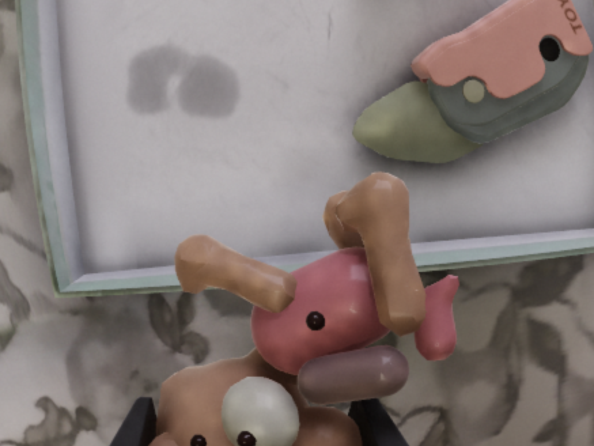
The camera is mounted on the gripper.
Looking at this photo, is point (x=159, y=48) or the toy figurine at (x=320, y=328) farther from where the picture was taken?
Answer:
Point (x=159, y=48)
Estimate the distance between the camera and the pink green toy at (x=458, y=80). Answer in cm.
Answer:
18.4cm
Is point (x=114, y=68) further back in the scene than point (x=146, y=403)? Reply YES or NO.
Answer:
YES
Report the point-to-point distance between point (x=114, y=68) and point (x=159, y=48). Answer in cm.
Answer:
1.9cm
